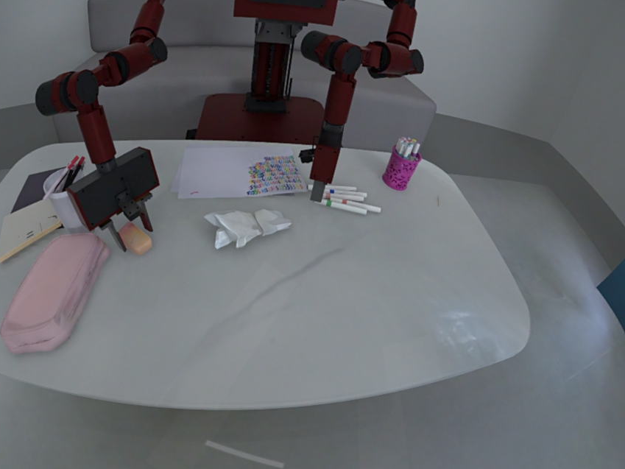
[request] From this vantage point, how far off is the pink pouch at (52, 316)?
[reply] That's 34 centimetres.
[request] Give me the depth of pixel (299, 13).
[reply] 74 centimetres.
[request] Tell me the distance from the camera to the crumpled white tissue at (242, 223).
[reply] Roughly 55 centimetres.
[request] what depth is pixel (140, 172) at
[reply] It's 46 centimetres away.
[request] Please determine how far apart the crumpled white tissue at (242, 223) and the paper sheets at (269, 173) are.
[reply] Somewhere around 24 centimetres.
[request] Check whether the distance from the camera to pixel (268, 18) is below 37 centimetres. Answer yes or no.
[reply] No.
